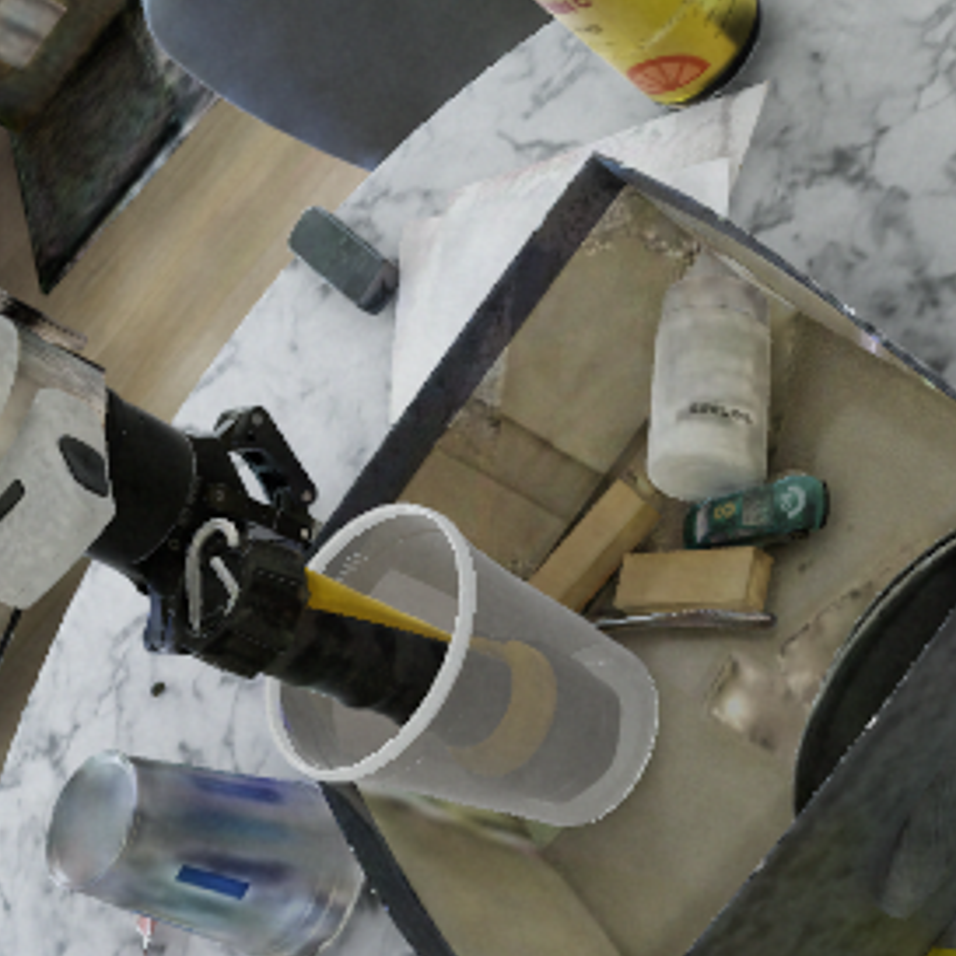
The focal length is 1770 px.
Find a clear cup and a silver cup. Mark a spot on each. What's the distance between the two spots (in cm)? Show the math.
Clear cup: pixel (527, 740), depth ≈ 71.8 cm
Silver cup: pixel (176, 831), depth ≈ 80.8 cm
Difference across the image ≈ 17.6 cm
Depth difference = 80.8 - 71.8 = 9.0 cm
Total distance = sqrt(difference across the image^2 + depth difference^2) = sqrt(17.6^2 + 9.0^2) = 19.8 cm
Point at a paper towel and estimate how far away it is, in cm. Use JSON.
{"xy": [656, 145], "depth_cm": 93.4}
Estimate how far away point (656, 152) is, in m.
0.932
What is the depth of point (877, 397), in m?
0.775
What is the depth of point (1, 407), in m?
0.755
